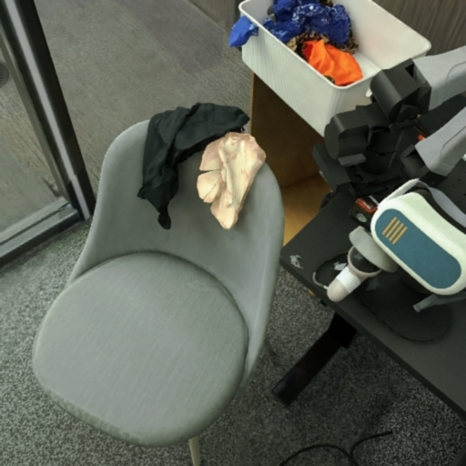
Can you estimate how long the pale pink cloth at [245, 151] is? In centimetres, please. Number only. 17.3
Camera-to-hand controller at [340, 288] range? In centimetres, please. Number only. 87.0
Which has the larger depth value, the headset at [432, 223] or the black cloth at [176, 142]? black cloth
To pick up the pale pink cloth at [245, 151], how wide is it across? In centimetres, please. Number only. 10.6
